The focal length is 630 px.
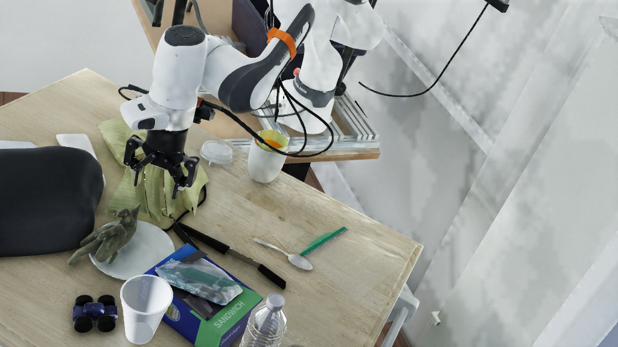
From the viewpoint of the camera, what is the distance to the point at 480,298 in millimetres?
1350

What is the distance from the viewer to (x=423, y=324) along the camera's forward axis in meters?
2.446

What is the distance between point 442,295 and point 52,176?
5.119 ft

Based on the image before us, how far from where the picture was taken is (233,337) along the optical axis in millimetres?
1166

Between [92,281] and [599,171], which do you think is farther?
[92,281]

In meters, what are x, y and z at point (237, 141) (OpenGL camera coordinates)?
(-0.203, 0.090, -1.794)

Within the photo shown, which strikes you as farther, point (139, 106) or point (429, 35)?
point (429, 35)

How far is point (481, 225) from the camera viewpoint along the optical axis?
2143 mm

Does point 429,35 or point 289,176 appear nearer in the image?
point 289,176

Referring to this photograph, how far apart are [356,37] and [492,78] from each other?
675 millimetres

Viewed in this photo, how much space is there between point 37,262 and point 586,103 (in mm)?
1047

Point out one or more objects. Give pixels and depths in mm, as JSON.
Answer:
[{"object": "toy car", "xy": [84, 321], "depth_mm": 1096}, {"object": "plastic cup", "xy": [147, 298], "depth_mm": 1138}, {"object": "metal spoon", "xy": [295, 261], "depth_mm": 1399}]

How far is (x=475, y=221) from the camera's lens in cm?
217.1

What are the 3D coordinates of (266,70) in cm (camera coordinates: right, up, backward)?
(-7.7, 18.6, -114.1)

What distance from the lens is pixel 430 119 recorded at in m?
2.434

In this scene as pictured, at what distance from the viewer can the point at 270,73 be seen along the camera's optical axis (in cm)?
115.4

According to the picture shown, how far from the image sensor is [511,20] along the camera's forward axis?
203.9 centimetres

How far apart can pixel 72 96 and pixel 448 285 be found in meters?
1.437
